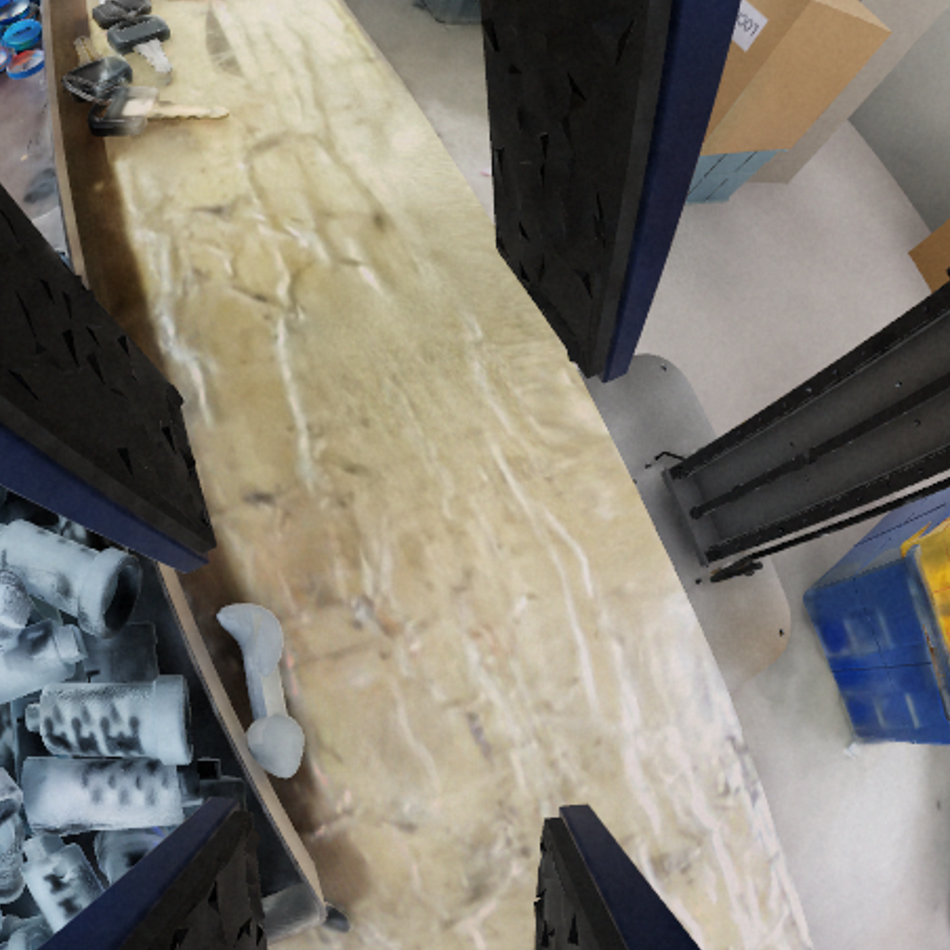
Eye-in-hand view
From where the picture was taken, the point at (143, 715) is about nine centimetres away.
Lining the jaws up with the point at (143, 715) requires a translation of five centimetres to the left and one centimetre up.
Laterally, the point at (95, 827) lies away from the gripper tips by six centimetres to the left.
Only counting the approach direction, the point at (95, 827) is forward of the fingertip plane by three centimetres.
